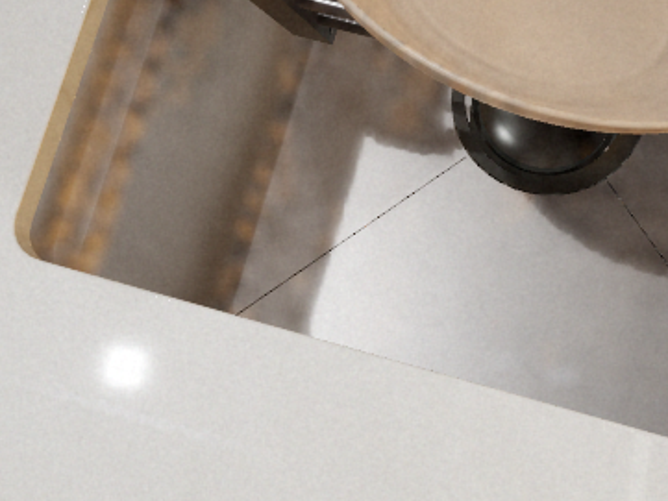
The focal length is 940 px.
Where along the depth axis is point [13, 97], counting from the camera, in cm? Number only. Answer: 32.4
What is the true 3D distance from point [12, 126] to point [456, 383], in cm? Number only. Answer: 17.1
Where along the depth axis is point [104, 383], counting from the camera, in cm? Number only. Answer: 30.4
Guess how far point [515, 82] is from the lens. Measure in cm. Number only. Answer: 32.7
